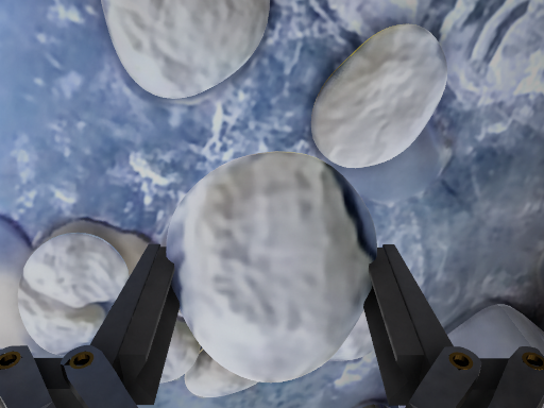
estimated depth of the white dough located at [289, 256] ... 16 cm.
the point at [464, 364] depth from viewpoint ... 12 cm.
camera range to the point at [116, 294] ... 35 cm.
